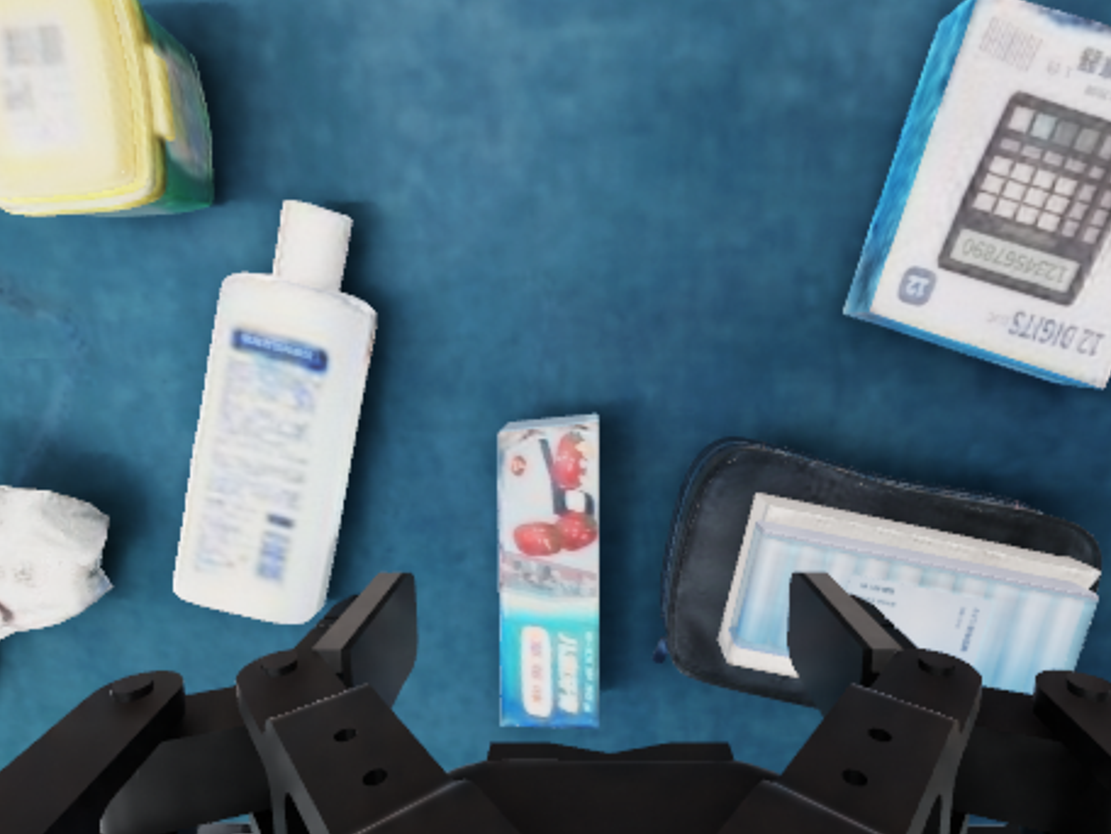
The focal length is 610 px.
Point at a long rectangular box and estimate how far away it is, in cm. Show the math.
Position in the image: (539, 579)
Opposite edges: (548, 420), (548, 726)
Apparent size = 726 − 420 = 306 px
True size ≈ 15.9 cm
Depth = focal length × true size / apparent size = 610 × 15.9 / 306 = 31.7 cm
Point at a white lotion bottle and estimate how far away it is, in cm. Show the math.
Position in the image: (276, 335)
Opposite edges: (242, 614), (302, 285)
Apparent size = √((302 − 242)² + (614 − 285)²) = 334 px
True size ≈ 16.8 cm
Depth = focal length × true size / apparent size = 610 × 16.8 / 334 = 30.7 cm
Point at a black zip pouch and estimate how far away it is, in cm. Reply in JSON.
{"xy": [690, 591], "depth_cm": 30.2}
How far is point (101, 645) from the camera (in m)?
0.35
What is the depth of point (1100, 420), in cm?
32.6
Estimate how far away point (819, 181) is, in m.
0.31
